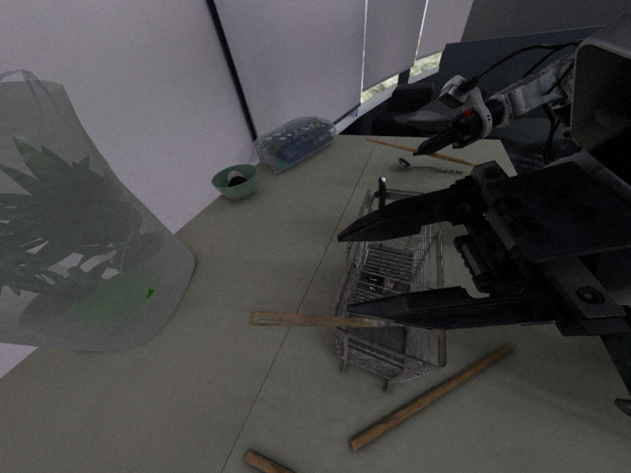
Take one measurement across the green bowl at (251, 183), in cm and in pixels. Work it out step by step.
Physical size ≈ 12.9 cm
Edge pixels: (211, 182), (257, 182)
Size in the image = 257 − 211 = 46 px
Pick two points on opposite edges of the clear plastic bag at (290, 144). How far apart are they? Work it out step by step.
Physical size ≈ 14.1 cm
Edge pixels: (281, 125), (300, 162)
Size in the image = √((300 − 281)² + (162 − 125)²) = 42 px
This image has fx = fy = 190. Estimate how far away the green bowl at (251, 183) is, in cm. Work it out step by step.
Depth = focal length × physical size / size in the image = 190 × 12.9 / 46 = 53.3 cm
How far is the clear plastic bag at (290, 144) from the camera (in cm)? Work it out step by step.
Depth = focal length × physical size / size in the image = 190 × 14.1 / 42 = 63.8 cm
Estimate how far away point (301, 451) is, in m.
0.206
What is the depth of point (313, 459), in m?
0.201
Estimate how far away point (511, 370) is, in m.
0.232
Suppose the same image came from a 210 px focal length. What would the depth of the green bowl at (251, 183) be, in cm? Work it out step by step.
Depth = focal length × physical size / size in the image = 210 × 12.9 / 46 = 58.9 cm
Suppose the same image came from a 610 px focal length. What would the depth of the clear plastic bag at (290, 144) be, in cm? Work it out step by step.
Depth = focal length × physical size / size in the image = 610 × 14.1 / 42 = 204.8 cm
